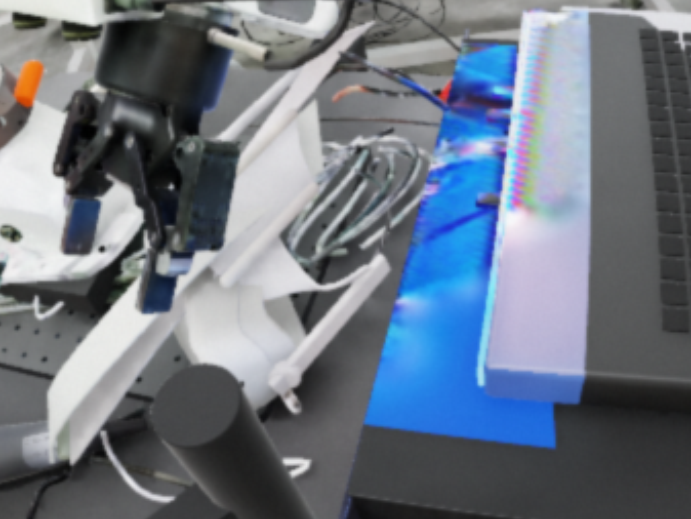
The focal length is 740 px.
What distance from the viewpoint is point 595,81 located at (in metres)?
0.538

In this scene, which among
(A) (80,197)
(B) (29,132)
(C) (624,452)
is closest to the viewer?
(C) (624,452)

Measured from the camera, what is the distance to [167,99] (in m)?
0.376

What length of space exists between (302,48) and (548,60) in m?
1.788

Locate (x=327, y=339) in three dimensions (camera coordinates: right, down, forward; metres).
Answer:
(-0.013, 0.054, 0.495)

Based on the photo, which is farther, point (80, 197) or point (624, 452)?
point (80, 197)

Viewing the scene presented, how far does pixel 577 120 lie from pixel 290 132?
0.719 ft

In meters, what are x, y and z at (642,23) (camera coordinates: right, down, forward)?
(0.255, -0.209, 0.585)

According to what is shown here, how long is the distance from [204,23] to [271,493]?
0.250 meters

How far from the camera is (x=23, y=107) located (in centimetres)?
57.2

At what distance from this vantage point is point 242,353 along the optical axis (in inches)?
18.10

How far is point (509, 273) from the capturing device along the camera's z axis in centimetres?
42.7

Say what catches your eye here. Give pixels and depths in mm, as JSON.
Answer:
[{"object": "white vr headset", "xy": [275, 179], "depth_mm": 538}, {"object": "laptop", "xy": [642, 148], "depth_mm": 481}]

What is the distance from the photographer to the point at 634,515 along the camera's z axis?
0.349m

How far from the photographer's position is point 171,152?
0.383 meters

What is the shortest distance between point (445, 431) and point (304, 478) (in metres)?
0.139

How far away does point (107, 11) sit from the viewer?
29.8 centimetres
